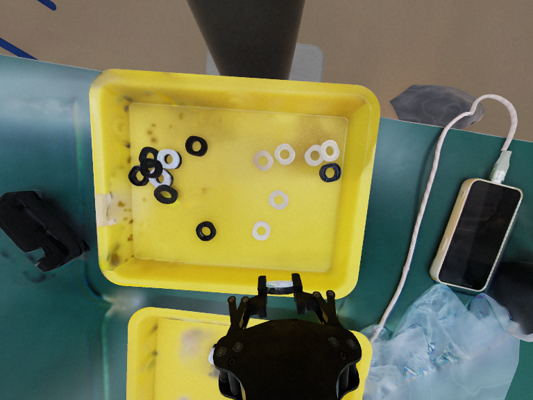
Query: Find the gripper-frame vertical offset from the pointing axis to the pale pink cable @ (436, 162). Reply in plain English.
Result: The up/down move of the end effector in its own frame that lines it up with the pale pink cable @ (436, 162) is 12.0cm up.
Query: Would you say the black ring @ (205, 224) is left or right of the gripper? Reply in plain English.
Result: Measured against the claw, the black ring @ (205, 224) lies left.
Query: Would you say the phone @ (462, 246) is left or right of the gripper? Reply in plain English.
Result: Measured against the claw, the phone @ (462, 246) lies right.
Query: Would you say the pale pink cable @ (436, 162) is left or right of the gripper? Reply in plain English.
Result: Measured against the claw, the pale pink cable @ (436, 162) lies right.
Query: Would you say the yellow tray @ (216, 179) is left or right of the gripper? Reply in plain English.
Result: Measured against the claw, the yellow tray @ (216, 179) lies left.
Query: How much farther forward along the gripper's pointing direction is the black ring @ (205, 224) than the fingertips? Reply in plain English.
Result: Depth-wise, along the approach, the black ring @ (205, 224) lies in front of the fingers by 6.5cm.
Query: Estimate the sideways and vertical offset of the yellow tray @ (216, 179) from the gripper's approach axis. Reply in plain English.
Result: In the gripper's frame, pointing the fingers straight at the yellow tray @ (216, 179) calls for a shift of 8.1cm to the left and 9.7cm up.
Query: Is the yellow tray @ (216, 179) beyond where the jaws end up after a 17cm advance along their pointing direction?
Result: No.
